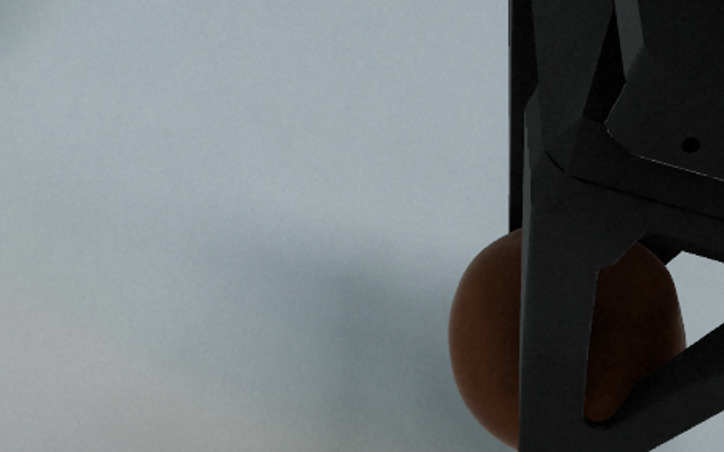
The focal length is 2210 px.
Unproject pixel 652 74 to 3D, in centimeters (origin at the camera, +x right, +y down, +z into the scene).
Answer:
(3.6, -1.9, 27.2)

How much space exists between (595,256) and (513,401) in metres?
0.052

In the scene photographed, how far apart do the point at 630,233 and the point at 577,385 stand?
4.7 cm

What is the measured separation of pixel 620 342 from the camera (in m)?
0.351

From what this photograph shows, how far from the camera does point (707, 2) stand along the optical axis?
0.936ft

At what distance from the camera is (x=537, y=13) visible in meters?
0.319

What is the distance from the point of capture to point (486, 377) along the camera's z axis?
35.5 cm

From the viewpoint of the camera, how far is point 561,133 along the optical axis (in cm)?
29.4

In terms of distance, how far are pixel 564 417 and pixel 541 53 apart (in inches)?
2.62

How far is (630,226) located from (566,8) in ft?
0.112

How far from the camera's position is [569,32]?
0.308 meters

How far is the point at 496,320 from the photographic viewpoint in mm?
354

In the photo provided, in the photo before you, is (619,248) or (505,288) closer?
(619,248)

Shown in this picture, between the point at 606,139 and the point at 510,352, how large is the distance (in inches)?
2.69

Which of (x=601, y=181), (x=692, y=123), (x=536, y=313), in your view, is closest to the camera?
(x=692, y=123)

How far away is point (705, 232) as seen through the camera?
0.300 metres

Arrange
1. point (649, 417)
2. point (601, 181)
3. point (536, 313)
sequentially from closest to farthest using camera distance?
1. point (601, 181)
2. point (536, 313)
3. point (649, 417)

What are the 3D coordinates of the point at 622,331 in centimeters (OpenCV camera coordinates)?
(4.1, 1.7, 35.1)

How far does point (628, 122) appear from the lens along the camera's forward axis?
276mm

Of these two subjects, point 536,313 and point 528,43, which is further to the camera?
point 528,43

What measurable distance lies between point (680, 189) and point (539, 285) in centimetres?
3.1

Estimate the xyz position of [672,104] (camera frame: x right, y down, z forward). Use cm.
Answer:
(3.8, -1.5, 27.3)

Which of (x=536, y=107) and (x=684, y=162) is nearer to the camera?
(x=684, y=162)
